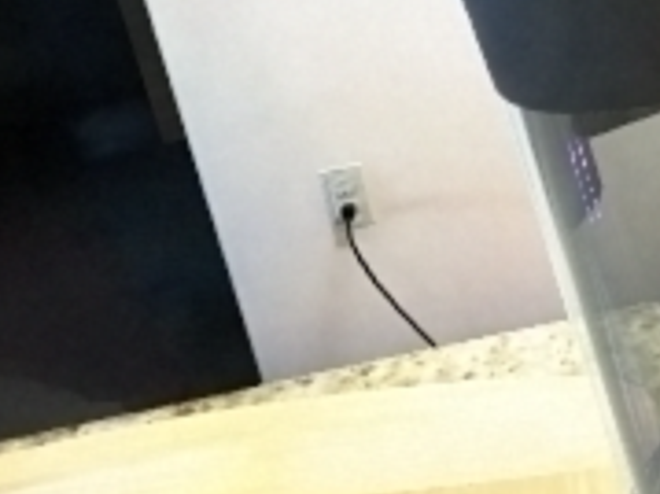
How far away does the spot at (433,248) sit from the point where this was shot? Roughly 1.82m
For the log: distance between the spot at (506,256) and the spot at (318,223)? Roughly 0.32m
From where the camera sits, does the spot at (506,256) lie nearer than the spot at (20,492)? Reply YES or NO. NO
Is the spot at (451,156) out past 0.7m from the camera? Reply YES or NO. YES
